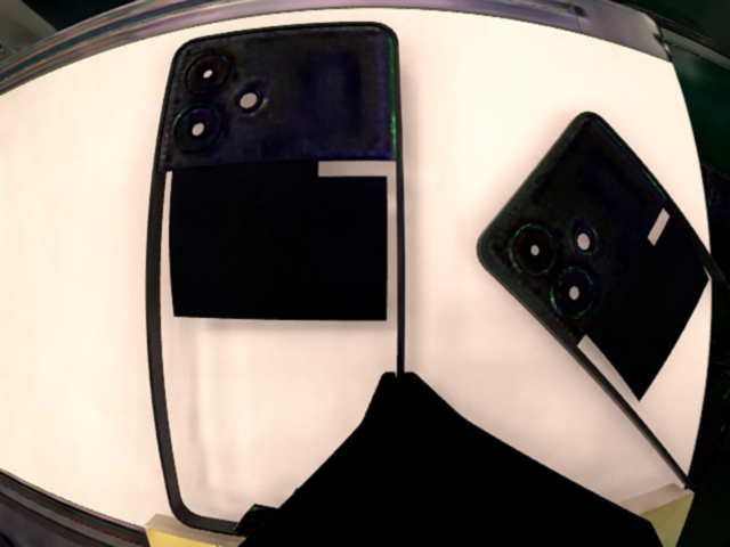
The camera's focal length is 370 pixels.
Query: Is point (676, 170) at less than 5 centimetres from the camera? (yes/no)
Result: No.
Query: How far away from the viewer does point (294, 473) sit, in cm? Just the number.
Result: 11.6
Query: If you measured straight from point (78, 78) to point (565, 153) with a ruler, what would you get, in cm? Just the number.
Result: 21.5
